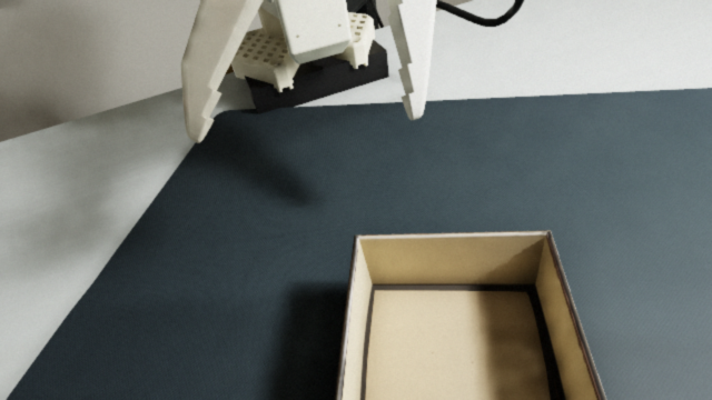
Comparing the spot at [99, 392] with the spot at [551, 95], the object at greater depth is the spot at [551, 95].
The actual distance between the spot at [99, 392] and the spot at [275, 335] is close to 2.6 in.
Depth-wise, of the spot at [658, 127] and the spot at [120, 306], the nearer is the spot at [120, 306].
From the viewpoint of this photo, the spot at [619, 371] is 5.2 in away.
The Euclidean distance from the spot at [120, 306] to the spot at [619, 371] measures 7.6 in.
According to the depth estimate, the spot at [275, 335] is 6.3 in from the camera.
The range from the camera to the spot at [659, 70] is 10.4 in.
